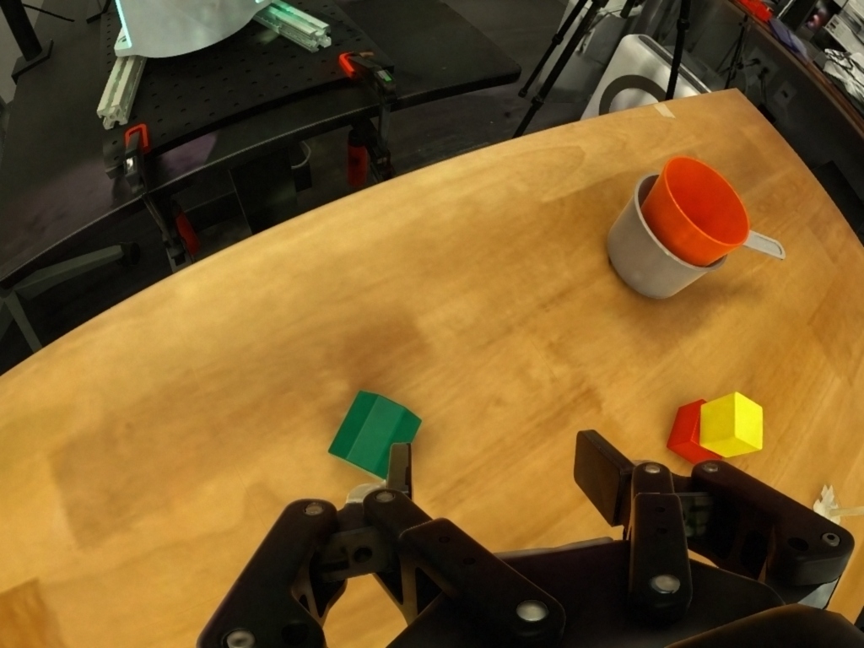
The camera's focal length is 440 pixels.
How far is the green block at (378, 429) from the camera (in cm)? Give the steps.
Actual span ≈ 4.0 cm
Opposite edges: (357, 469), (393, 401)
Apparent span = √((393 − 357)² + (469 − 401)²) = 77 px
Distance = focal length × actual span ÷ apparent span = 440 × 4.0 ÷ 77 = 22.9 cm
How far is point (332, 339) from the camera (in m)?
0.268
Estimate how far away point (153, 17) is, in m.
0.293
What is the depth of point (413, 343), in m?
0.275
